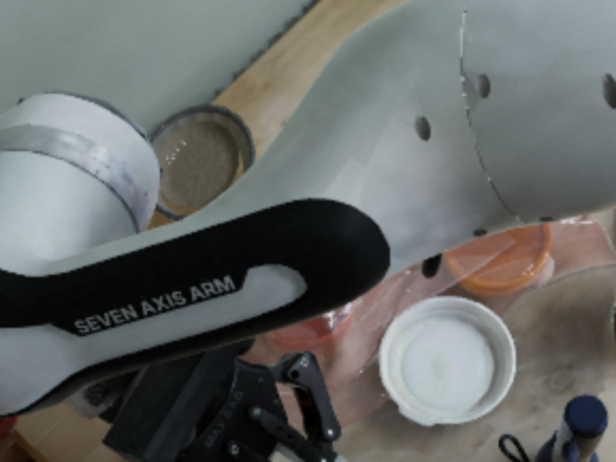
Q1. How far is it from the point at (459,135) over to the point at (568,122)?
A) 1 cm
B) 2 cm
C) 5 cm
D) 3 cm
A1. C) 5 cm

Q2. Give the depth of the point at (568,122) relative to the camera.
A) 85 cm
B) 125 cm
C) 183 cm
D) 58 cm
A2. D) 58 cm

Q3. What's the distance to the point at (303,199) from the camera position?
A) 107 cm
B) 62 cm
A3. B) 62 cm

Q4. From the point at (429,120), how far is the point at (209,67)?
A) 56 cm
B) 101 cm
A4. A) 56 cm

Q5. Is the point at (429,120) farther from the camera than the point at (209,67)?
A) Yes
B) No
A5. B) No

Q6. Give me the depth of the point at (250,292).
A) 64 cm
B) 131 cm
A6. A) 64 cm

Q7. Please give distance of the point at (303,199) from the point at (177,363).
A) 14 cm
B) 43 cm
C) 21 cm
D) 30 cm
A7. C) 21 cm

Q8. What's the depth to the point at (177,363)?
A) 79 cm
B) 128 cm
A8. A) 79 cm

